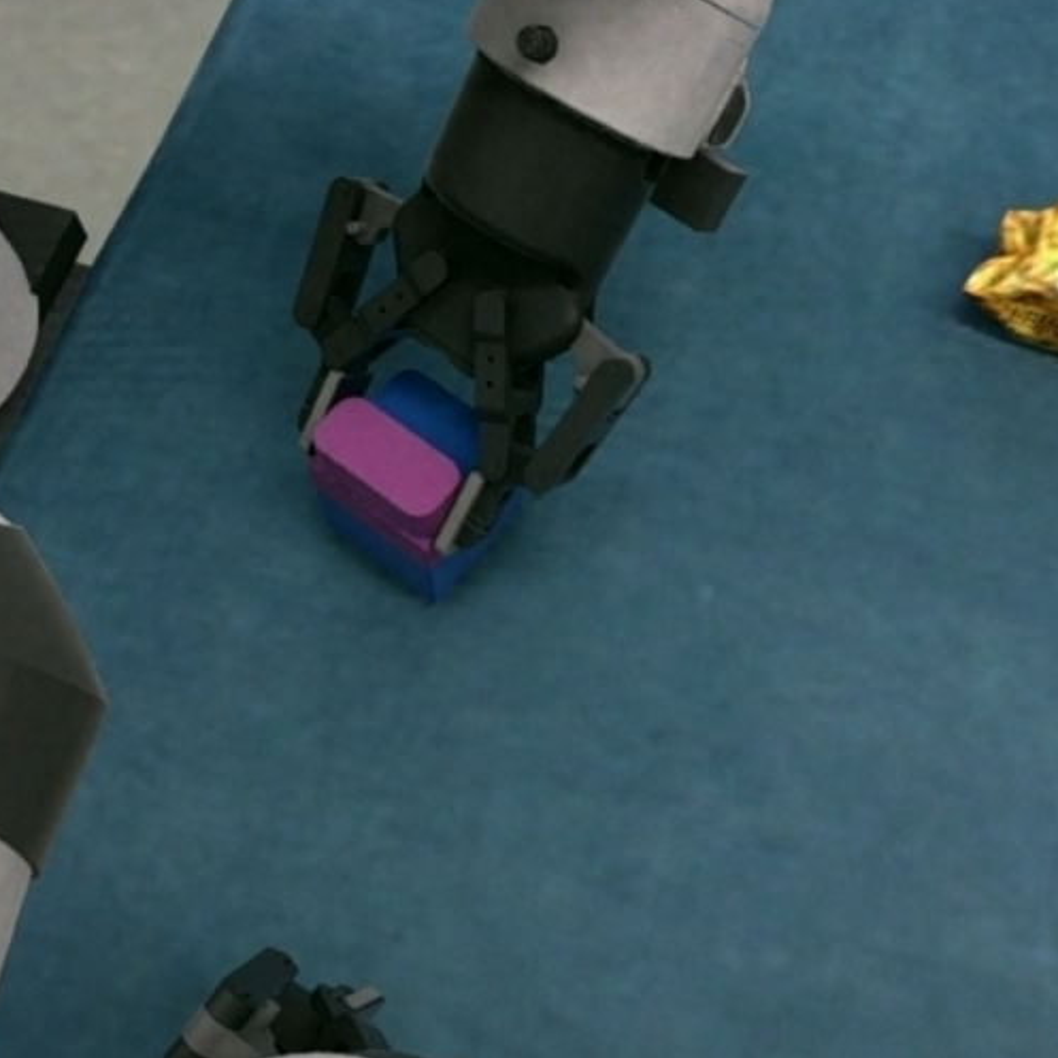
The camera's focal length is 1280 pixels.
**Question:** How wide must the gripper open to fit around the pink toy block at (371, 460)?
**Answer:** About 60 millimetres

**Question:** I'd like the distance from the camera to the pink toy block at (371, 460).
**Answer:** About 486 millimetres

